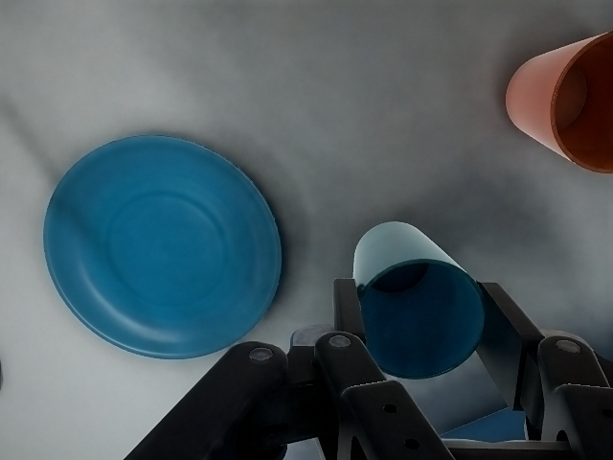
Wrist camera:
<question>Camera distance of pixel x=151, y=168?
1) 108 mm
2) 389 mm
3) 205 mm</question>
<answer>3</answer>
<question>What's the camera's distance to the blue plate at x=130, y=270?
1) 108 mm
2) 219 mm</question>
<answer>2</answer>
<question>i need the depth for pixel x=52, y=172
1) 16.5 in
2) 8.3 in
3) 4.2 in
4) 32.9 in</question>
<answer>2</answer>
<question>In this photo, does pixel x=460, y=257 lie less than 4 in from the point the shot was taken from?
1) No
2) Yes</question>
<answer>1</answer>
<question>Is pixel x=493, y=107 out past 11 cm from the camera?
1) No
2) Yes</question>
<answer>2</answer>
